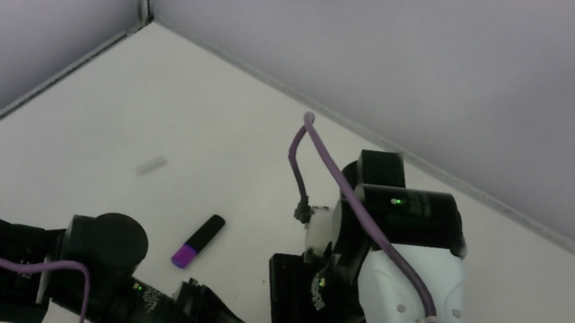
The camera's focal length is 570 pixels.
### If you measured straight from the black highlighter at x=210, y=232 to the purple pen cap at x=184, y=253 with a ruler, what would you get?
Approx. 5.4 cm

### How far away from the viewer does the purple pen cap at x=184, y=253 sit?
Approx. 85.5 cm

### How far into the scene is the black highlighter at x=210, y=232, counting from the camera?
Approx. 88.6 cm

